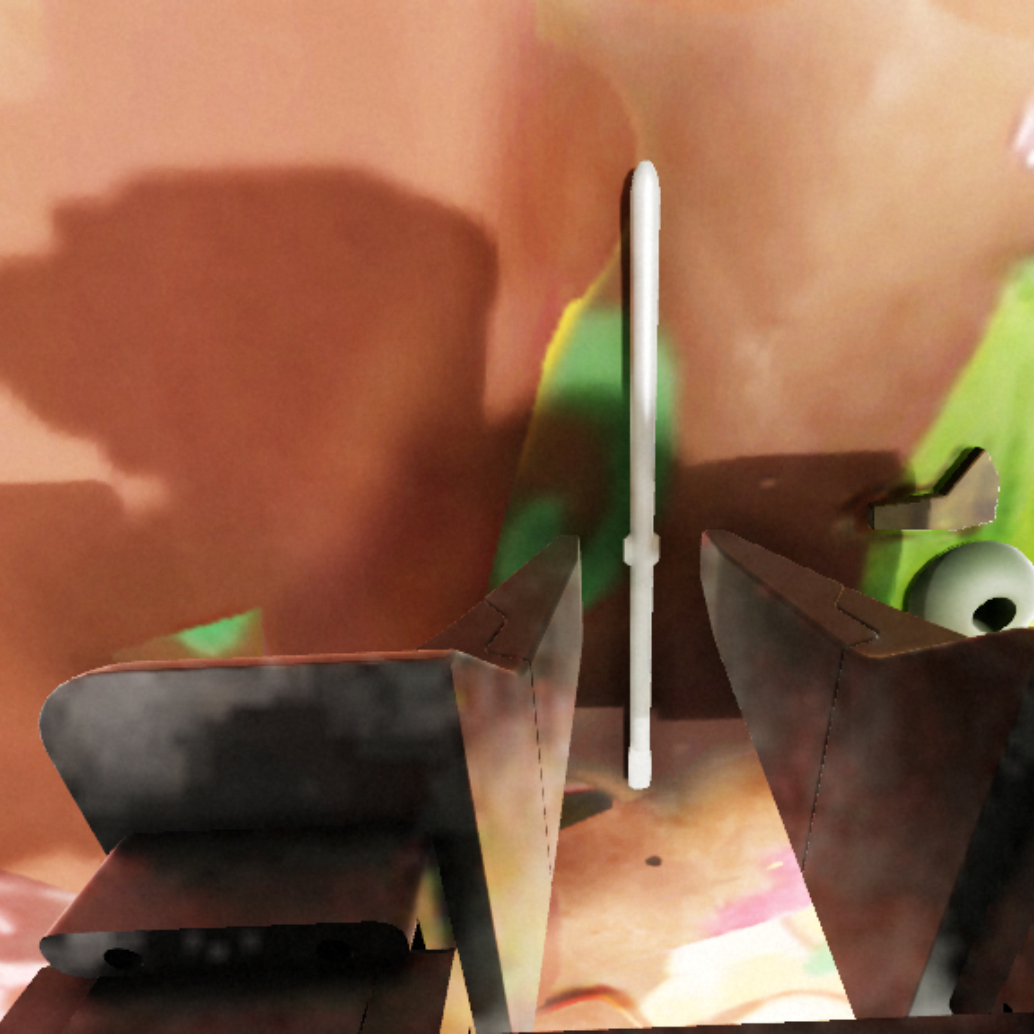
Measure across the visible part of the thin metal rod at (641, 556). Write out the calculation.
Real size ≈ 13.1 cm
Endpoints: (640, 787), (643, 161)
Apparent size = sqrt((643 - 640)^2 + (787 - 161)^2) = 626 px
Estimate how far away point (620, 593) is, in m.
0.12
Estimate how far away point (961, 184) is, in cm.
9.0
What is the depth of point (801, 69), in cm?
8.4
